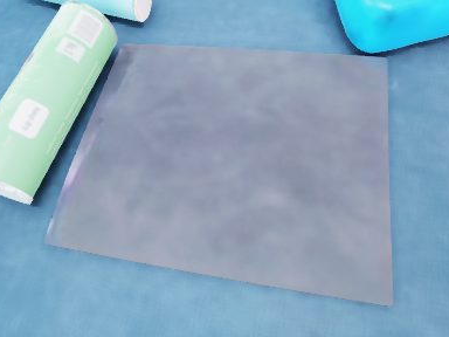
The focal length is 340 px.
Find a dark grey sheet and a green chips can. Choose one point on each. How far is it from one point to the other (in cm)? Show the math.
Dark grey sheet: at (190, 165), depth: about 32.9 cm
Green chips can: at (47, 71), depth: about 31.5 cm
Offset in the image plane: about 15.7 cm
Depth offset = 32.9 - 31.5 = 1.4 cm
Total distance = sqrt(offset in the image plane^2 + depth offset^2) = sqrt(15.7^2 + 1.4^2) = 15.8 cm
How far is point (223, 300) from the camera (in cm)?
28.0
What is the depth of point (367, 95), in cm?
33.8
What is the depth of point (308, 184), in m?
0.309
